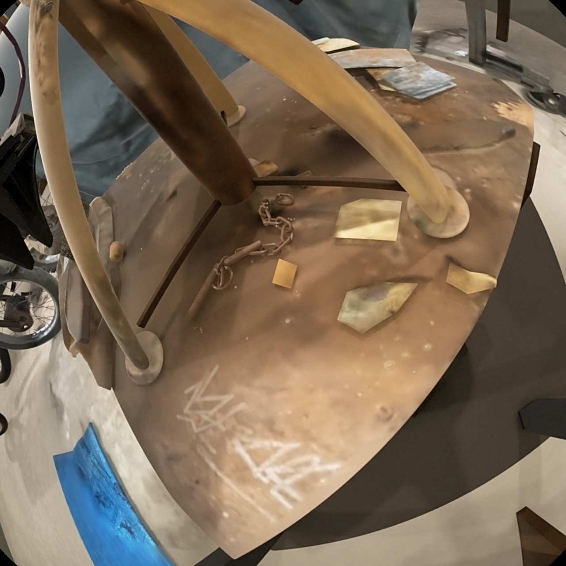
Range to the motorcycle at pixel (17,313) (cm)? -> 70.6 centimeters
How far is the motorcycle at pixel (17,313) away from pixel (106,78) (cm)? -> 99.3 centimeters
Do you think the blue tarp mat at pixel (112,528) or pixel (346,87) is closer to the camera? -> pixel (346,87)
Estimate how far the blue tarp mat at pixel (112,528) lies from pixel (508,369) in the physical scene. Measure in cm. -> 131.8 centimeters
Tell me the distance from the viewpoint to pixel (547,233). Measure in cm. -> 46.7 centimeters
